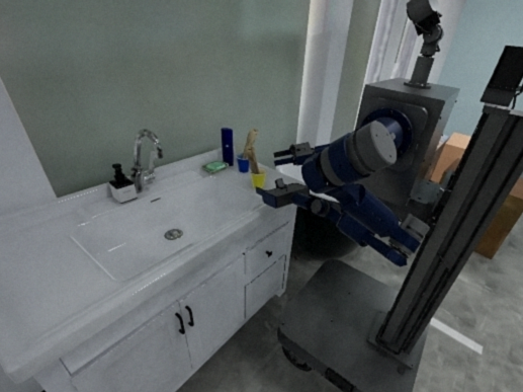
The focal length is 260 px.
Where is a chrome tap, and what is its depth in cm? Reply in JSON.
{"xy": [136, 172], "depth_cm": 96.4}
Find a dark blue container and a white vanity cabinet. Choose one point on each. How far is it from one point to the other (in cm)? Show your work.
Dark blue container: pixel (227, 150), depth ≈ 127.1 cm
White vanity cabinet: pixel (255, 266), depth ≈ 116.8 cm
Gap across the image ≈ 55.7 cm
Depth gap = 127.1 − 116.8 = 10.3 cm
Total distance = √(gap across the image² + depth gap²) = √(55.7² + 10.3²) = 56.6 cm
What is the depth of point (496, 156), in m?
0.623
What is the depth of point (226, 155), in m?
1.286
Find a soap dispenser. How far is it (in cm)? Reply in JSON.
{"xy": [122, 196], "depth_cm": 93.5}
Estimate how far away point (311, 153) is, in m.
1.217
